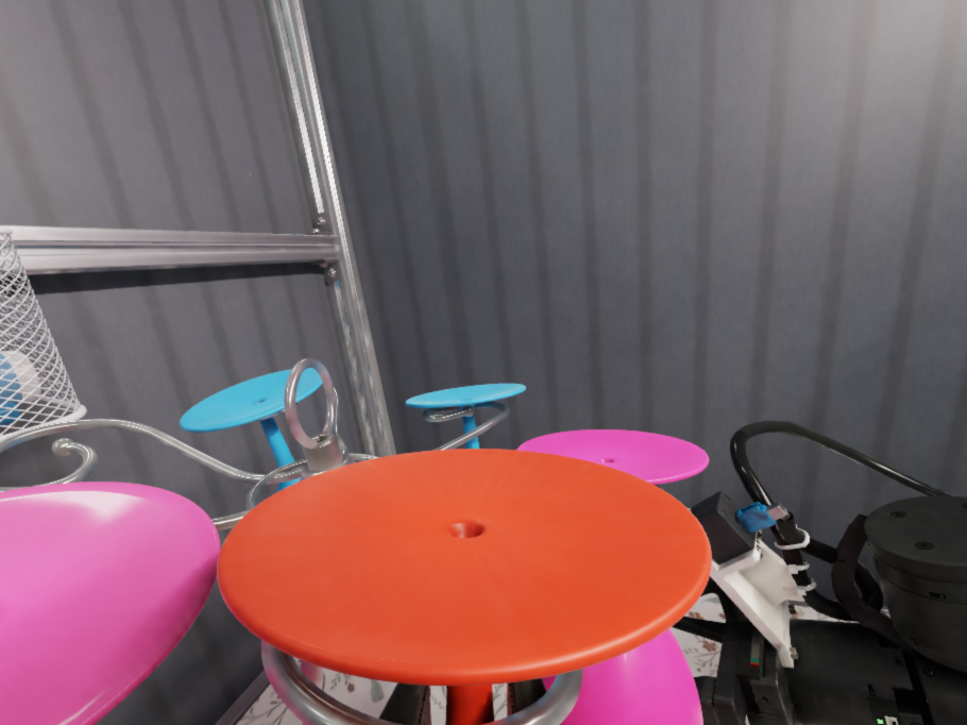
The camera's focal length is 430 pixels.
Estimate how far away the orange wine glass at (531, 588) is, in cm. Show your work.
True size ≈ 5.7 cm
Edges: (219, 588), (704, 588)
Size in pixels = 704 - 219 = 485 px
Depth = focal length * true size / size in pixels = 430 * 5.7 / 485 = 5.1 cm
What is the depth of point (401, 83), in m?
0.51
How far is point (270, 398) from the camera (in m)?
0.24
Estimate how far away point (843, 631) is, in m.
0.25
